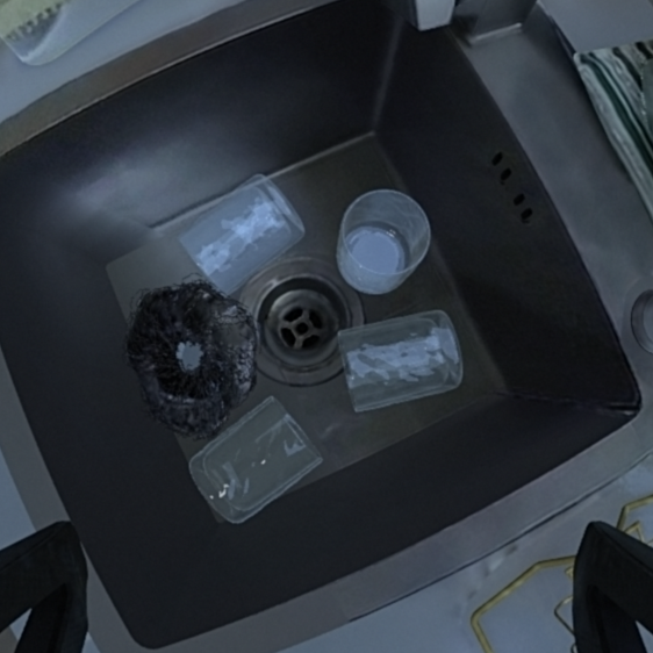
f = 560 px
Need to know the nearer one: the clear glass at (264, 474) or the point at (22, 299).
point at (22, 299)

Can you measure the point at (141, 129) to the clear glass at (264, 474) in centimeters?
26.5

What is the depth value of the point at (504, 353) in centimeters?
43.7

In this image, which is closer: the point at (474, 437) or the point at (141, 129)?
point at (141, 129)

